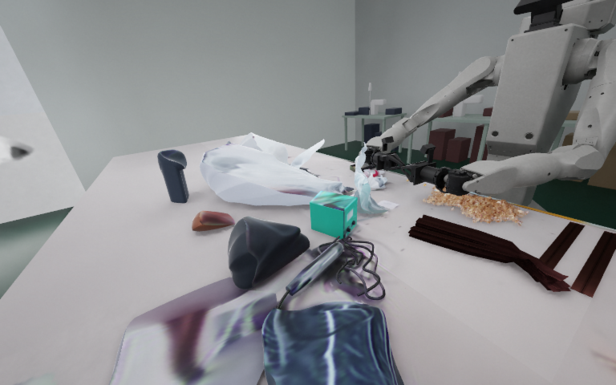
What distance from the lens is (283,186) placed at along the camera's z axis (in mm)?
867

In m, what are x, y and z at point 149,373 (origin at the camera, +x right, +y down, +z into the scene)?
(-0.265, 0.303, 0.379)

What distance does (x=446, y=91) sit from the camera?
118.9 centimetres

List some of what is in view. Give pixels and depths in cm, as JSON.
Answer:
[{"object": "dark brown strip", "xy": [593, 265], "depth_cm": 51.9}]

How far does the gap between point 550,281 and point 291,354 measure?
0.542 m

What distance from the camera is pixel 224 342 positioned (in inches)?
16.73

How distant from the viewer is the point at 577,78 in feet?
2.820

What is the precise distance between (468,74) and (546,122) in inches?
15.70

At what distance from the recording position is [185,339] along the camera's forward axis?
0.431 meters

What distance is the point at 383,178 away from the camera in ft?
3.416

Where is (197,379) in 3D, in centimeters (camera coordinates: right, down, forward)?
(-17.8, 30.1, 36.5)

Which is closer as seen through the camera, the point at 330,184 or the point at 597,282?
the point at 597,282

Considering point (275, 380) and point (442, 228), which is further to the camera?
point (442, 228)

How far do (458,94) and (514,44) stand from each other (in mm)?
273

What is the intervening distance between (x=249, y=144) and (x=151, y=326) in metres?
1.038

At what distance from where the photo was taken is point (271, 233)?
0.568 meters

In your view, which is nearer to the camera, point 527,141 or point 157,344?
point 157,344

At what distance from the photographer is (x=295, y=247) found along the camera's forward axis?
62.2 cm
